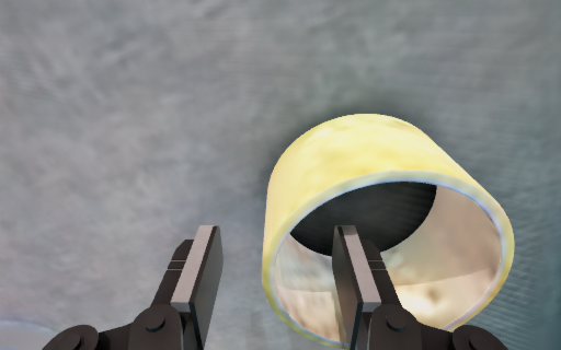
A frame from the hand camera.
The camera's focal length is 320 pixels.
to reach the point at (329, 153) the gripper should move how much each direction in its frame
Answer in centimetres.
right by 1.8 centimeters, up by 3.8 centimeters and forward by 0.8 centimeters
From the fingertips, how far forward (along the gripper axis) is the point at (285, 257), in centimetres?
1.6 centimeters
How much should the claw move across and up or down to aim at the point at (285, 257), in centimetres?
right by 0.3 centimeters and down by 1.8 centimeters
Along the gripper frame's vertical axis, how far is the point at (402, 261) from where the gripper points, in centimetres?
down by 3.0 centimeters
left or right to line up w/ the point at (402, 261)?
right
